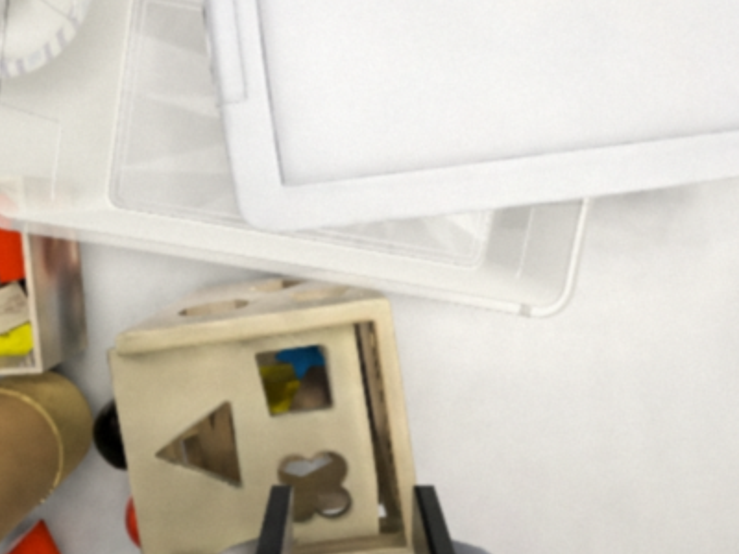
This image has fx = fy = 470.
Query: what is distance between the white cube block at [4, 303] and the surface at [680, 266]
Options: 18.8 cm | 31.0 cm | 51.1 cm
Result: 51.1 cm
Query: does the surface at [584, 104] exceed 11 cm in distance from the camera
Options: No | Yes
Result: Yes
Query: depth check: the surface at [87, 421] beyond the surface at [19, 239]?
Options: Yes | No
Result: Yes
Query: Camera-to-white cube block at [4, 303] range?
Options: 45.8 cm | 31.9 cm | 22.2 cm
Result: 31.9 cm
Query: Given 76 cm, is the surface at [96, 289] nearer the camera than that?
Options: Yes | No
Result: Yes
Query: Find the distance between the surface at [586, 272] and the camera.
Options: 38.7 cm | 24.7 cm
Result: 38.7 cm
